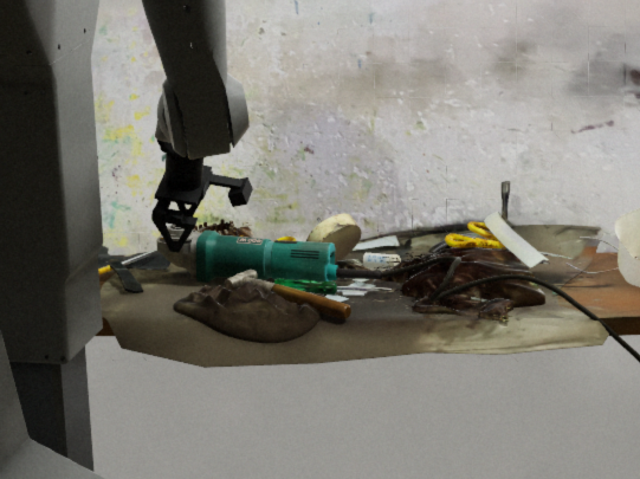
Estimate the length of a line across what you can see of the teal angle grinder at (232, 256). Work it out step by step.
True span ≈ 12.3 cm
Opposite edges: (196, 256), (270, 256)
Span in pixels = 270 - 196 = 74 px
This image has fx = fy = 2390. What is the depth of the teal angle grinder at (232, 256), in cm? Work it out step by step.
Depth = focal length × true span / span in pixels = 2390 × 12.3 / 74 = 397.3 cm
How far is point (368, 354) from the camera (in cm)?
367.1
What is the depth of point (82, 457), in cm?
338.9
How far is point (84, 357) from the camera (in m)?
3.38
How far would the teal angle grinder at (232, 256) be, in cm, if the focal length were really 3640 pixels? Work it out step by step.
Depth = focal length × true span / span in pixels = 3640 × 12.3 / 74 = 605.0 cm
